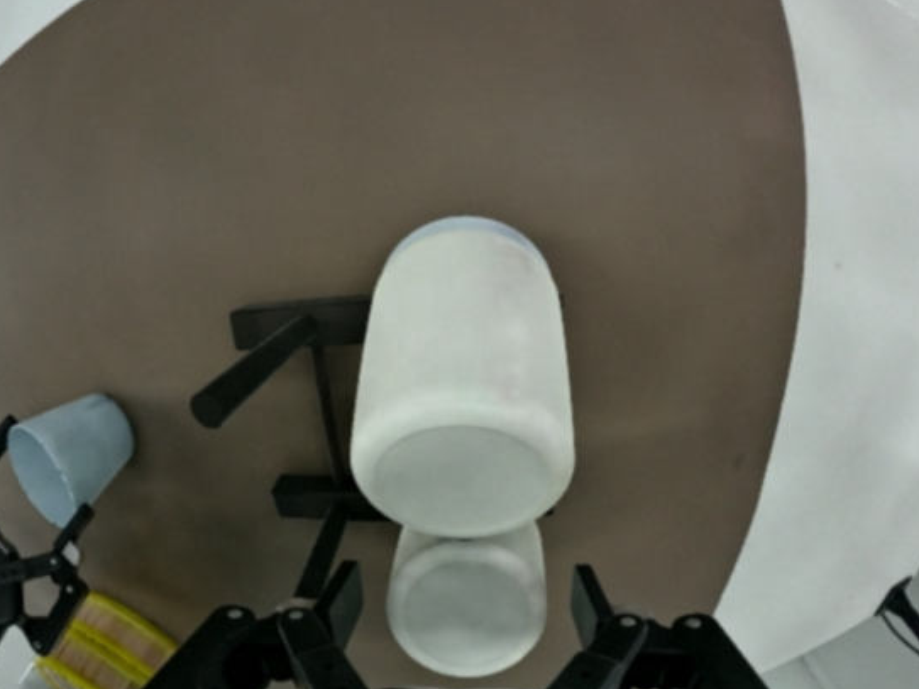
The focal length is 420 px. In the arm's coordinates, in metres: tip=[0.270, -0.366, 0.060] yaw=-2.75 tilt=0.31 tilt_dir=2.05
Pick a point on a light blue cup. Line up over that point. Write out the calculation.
Light blue cup: at (80, 444)
Where the gripper would land: (466, 492)
Gap right in the picture ≈ -0.242 m
Gap up in the picture ≈ 0.023 m
Picture right, in the arm's axes = (cos(yaw), sin(yaw)) = (cos(-2.75), sin(-2.75)) = (-0.924, -0.382)
Picture up, in the arm's axes = (-sin(yaw), cos(yaw)) = (0.382, -0.924)
Move = gap right × picture right + gap up × picture up = -0.242 × (-0.924, -0.382) + 0.023 × (0.382, -0.924) = (0.232, 0.071) m
Goal = tip + move = (0.270, -0.366) + (0.232, 0.071) = (0.502, -0.295) m
Length of the move = √(0.232² + 0.071²) = 0.243 m
Already lined up (within 0.02 m)? 0.243 ≥ 0.02, so no
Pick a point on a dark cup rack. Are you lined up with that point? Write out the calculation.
Dark cup rack: at (293, 332)
Where the gripper would land: (466, 492)
Gap right in the picture ≈ -0.075 m
Gap up in the picture ≈ 0.086 m
Picture right, in the arm's axes = (cos(yaw), sin(yaw)) = (cos(-2.75), sin(-2.75)) = (-0.924, -0.382)
Picture up, in the arm's axes = (-sin(yaw), cos(yaw)) = (0.382, -0.924)
Move = gap right × picture right + gap up × picture up = -0.075 × (-0.924, -0.382) + 0.086 × (0.382, -0.924) = (0.102, -0.051) m
Goal = tip + move = (0.270, -0.366) + (0.102, -0.051) = (0.372, -0.417) m
Length of the move = √(0.102² + (-0.051)²) = 0.114 m
Lined up (within 0.02 m)? 0.114 ≥ 0.02, so no
